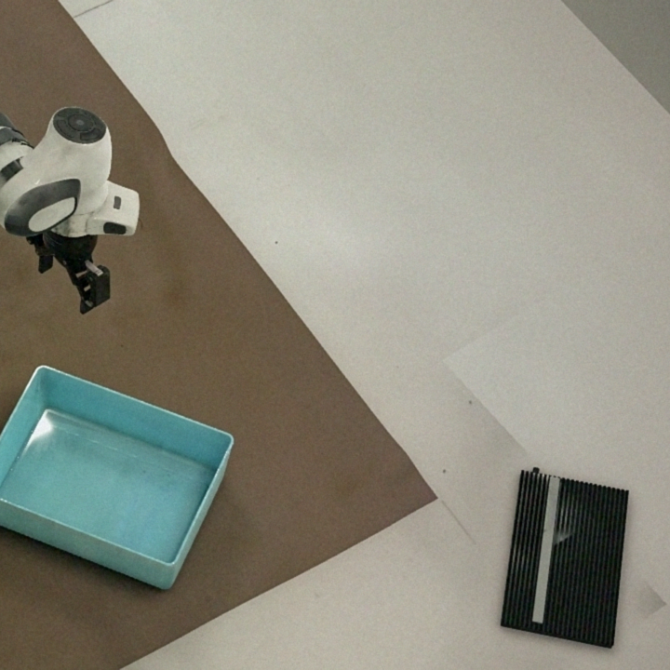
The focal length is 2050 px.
- Is the light blue box @ (140, 511) small enough across to fit a 0.8 metres opening?
- Yes.
- Edge to edge, how wide is the black ribbed slab @ (554, 577)? I need it in metres.
- 0.16 metres.
- What distance separates the black ribbed slab @ (554, 577) from the light blue box @ (140, 511)? I need it in metres.
- 0.61 metres.
